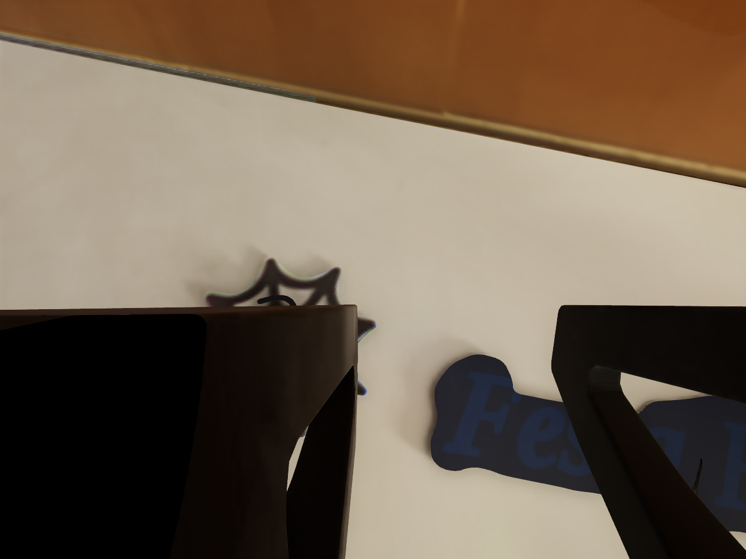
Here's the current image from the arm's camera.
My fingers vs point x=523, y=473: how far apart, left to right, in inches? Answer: right by 1.1 inches
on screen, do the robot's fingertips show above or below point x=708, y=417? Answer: above
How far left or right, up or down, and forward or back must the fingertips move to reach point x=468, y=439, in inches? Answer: right by 0.5 inches; down by 2.0 inches; forward by 1.3 inches
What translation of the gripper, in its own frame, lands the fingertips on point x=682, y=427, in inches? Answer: right by 3.1 inches; down by 1.9 inches; forward by 1.4 inches
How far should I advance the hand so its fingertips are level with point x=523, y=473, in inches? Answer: 1.0 inches
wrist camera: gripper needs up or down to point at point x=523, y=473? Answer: down
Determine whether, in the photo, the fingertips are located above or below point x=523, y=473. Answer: above
